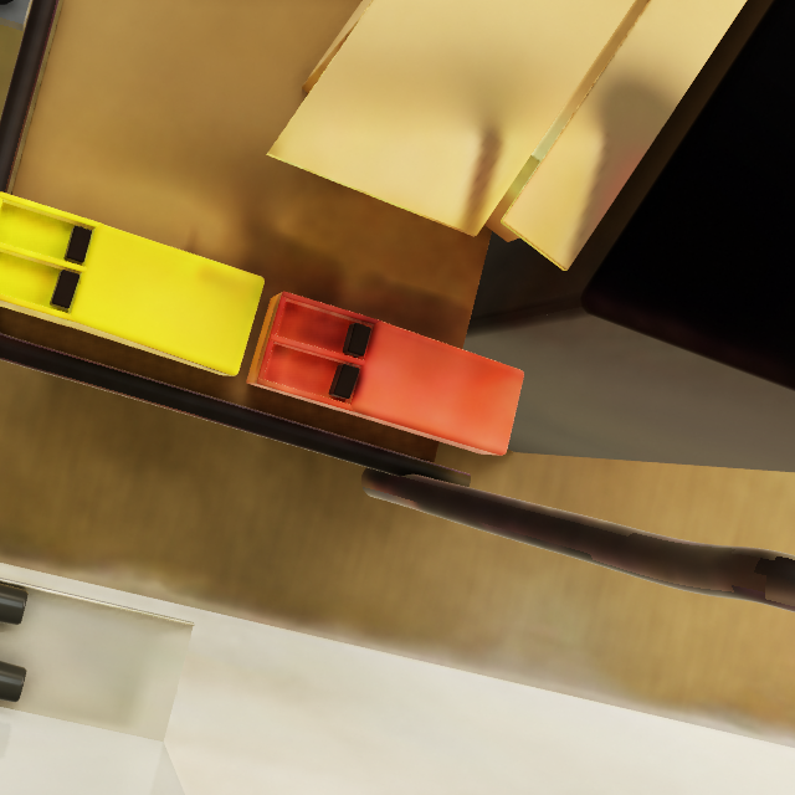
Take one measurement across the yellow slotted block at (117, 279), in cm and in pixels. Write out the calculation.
True span ≈ 5.5 cm
Endpoints: (100, 336), (132, 233)
Span in the image = √((132 − 100)² + (336 − 233)²) = 108 px
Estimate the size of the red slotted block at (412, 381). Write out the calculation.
True span ≈ 13.9 cm
Endpoints: (259, 335), (515, 412)
Span in the image = √((515 − 259)² + (412 − 335)²) = 267 px
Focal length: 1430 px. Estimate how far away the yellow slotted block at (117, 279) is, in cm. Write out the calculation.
Distance = focal length × true span / span in the image = 1430 × 5.5 / 108 = 72.8 cm
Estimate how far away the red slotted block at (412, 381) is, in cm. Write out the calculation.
Distance = focal length × true span / span in the image = 1430 × 13.9 / 267 = 74.4 cm
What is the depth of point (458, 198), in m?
0.64
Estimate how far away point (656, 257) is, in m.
0.68
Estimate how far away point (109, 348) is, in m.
0.74
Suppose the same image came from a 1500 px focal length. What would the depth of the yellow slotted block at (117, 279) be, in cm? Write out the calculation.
Distance = focal length × true span / span in the image = 1500 × 5.5 / 108 = 76.4 cm
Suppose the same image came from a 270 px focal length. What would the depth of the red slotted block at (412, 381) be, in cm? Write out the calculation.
Distance = focal length × true span / span in the image = 270 × 13.9 / 267 = 14.1 cm
